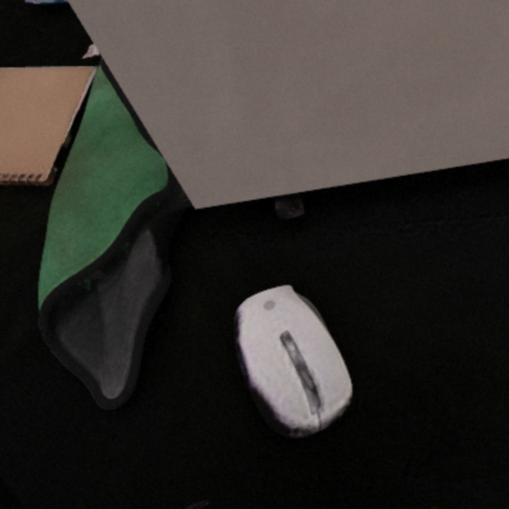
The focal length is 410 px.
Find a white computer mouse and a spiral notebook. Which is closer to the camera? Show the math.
White computer mouse: at (281, 318), depth ≈ 25.6 cm
Spiral notebook: at (33, 134), depth ≈ 39.3 cm
Depths: 25.6 < 39.3
Answer: white computer mouse
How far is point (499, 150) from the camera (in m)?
0.278
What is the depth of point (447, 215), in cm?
31.5
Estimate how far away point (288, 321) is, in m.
0.255
